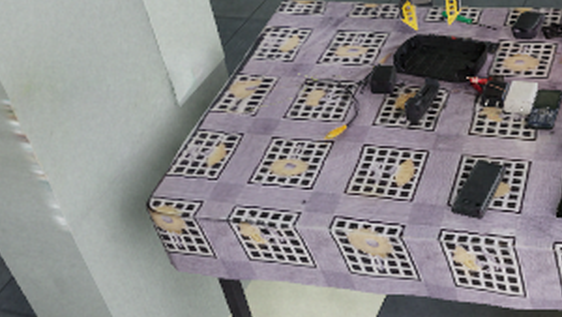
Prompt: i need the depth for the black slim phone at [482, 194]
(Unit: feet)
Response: 4.5

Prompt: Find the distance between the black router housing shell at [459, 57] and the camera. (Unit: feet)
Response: 5.7

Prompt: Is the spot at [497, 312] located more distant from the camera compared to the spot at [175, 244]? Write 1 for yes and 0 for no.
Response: 1

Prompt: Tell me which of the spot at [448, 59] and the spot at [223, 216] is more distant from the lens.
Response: spot at [448, 59]

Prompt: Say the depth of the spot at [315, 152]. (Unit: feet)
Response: 5.1

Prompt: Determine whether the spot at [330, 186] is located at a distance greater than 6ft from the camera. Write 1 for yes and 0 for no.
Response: 0

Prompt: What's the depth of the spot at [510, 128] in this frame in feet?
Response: 5.0

